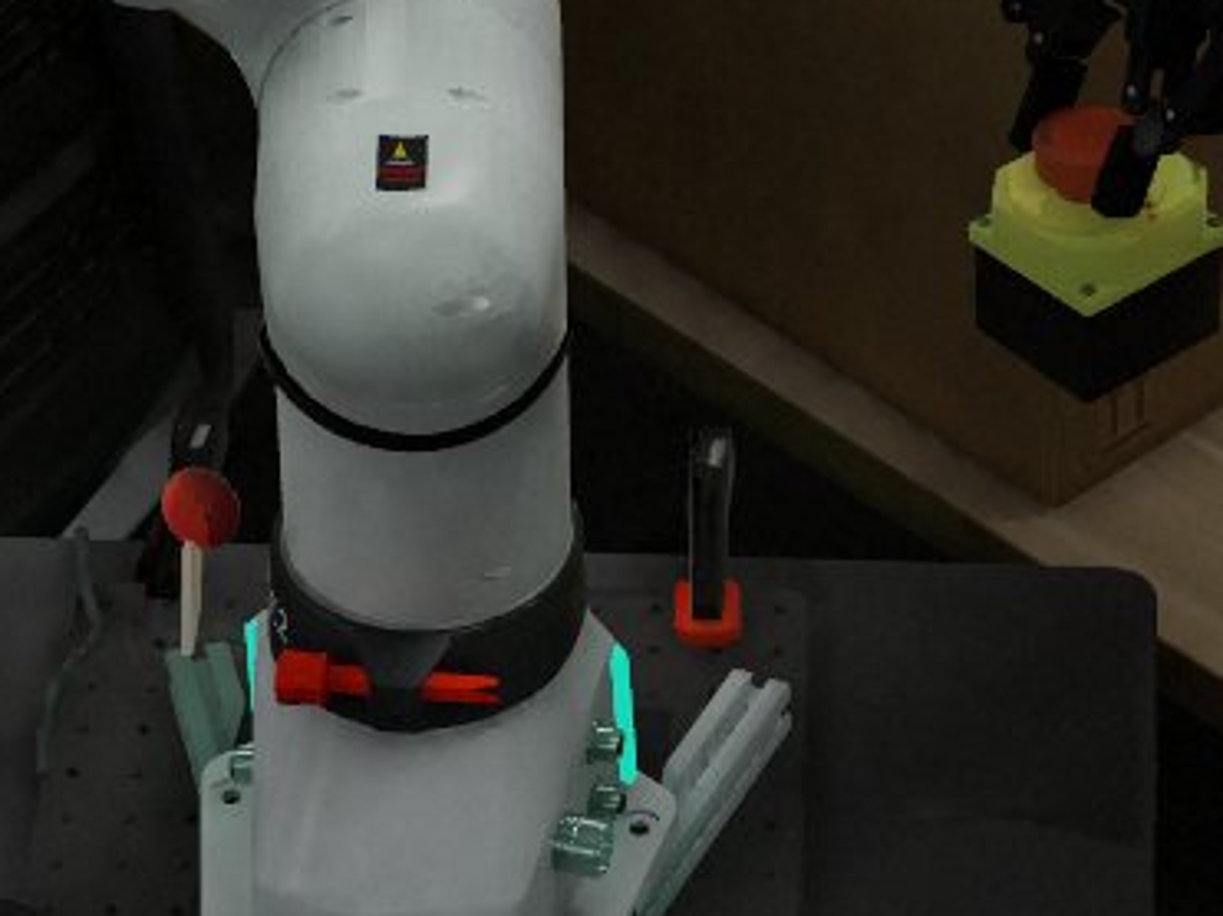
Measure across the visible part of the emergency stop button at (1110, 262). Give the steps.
Actual size ≈ 10.6 cm
Edges: (995, 180), (1212, 335)
Size in pixels = √((1212 - 995)² + (335 - 180)²) = 267 px
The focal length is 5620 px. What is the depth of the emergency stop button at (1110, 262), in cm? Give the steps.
Depth = focal length · actual size / size in pixels = 5620 · 10.6 / 267 = 223.1 cm
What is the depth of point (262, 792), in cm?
209.7
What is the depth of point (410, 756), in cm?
207.8
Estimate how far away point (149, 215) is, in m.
2.87
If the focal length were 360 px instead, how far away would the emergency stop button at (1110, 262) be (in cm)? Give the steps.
Depth = focal length · actual size / size in pixels = 360 · 10.6 / 267 = 14.3 cm
